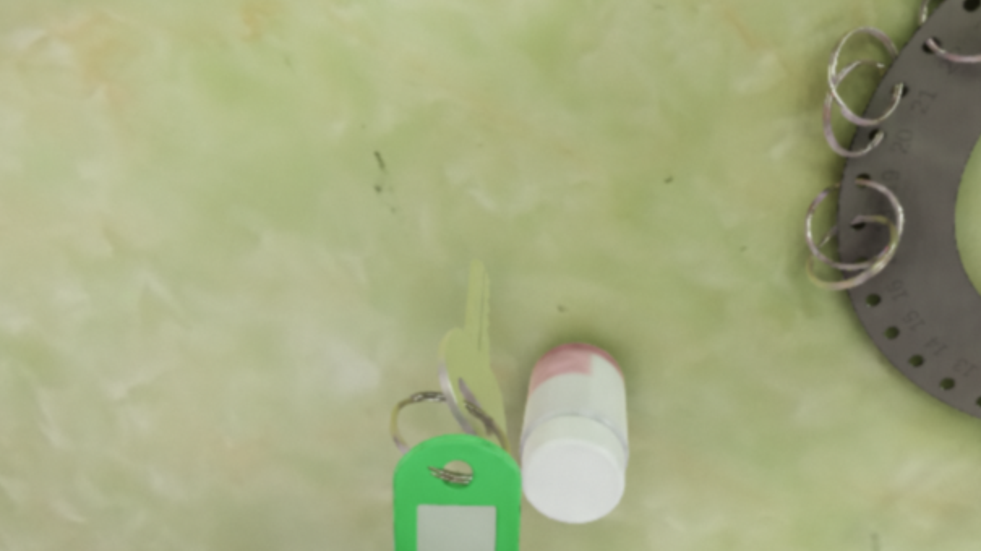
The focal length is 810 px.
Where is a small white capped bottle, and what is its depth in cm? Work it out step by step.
Pixel: (591, 396)
Opposite edges: (527, 399), (625, 408)
Span in the image = sqrt((625 - 527)**2 + (408 - 399)**2) = 98 px
Actual span ~ 2.7 cm
Depth = focal length * actual span / span in the image = 810 * 2.7 / 98 = 22.3 cm
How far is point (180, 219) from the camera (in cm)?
24.5
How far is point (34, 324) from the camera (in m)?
0.271
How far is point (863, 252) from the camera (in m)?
0.211
